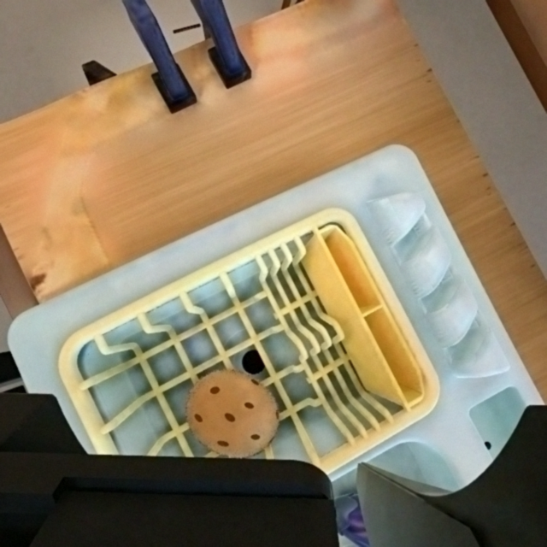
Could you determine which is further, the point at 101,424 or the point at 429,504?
the point at 101,424

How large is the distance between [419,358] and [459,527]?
14.5 centimetres

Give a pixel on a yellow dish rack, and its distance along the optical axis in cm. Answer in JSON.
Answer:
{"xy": [332, 269], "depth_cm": 20.9}

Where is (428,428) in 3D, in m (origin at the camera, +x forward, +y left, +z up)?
(0.208, -0.090, -0.090)

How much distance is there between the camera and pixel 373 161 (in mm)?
221

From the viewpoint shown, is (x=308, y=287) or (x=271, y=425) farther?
(x=308, y=287)

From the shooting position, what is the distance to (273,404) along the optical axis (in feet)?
0.742

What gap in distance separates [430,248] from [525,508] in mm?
163

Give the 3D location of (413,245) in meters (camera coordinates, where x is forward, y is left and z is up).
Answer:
(0.214, -0.083, 0.017)

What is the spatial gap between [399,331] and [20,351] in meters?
0.210

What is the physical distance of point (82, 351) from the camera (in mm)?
199

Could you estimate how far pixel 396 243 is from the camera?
211 mm

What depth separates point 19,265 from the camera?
29.2 cm

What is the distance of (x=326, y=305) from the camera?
239mm

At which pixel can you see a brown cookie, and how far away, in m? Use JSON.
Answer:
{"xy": [226, 401], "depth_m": 0.214}

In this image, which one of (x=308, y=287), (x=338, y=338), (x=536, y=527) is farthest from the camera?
(x=308, y=287)

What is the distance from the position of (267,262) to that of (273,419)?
0.099 m

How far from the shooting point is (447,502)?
7.4 cm

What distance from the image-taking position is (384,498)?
0.364 feet
